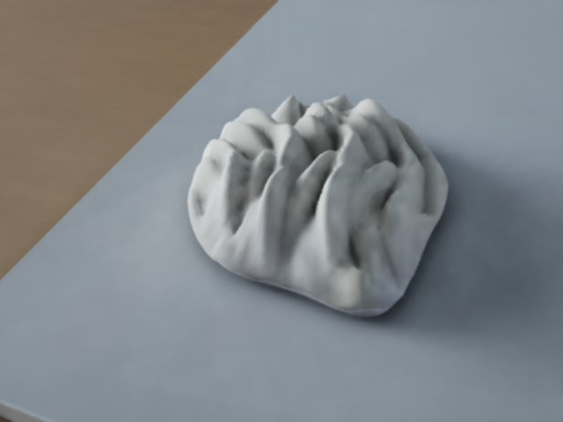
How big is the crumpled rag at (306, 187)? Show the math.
Actual span ≈ 13.3 cm
Edge pixels: (204, 152), (432, 231)
Apparent span = sqrt((432 - 204)^2 + (231 - 152)^2) = 241 px
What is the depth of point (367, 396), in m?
0.271
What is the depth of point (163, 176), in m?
0.390
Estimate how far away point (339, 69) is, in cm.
47.3
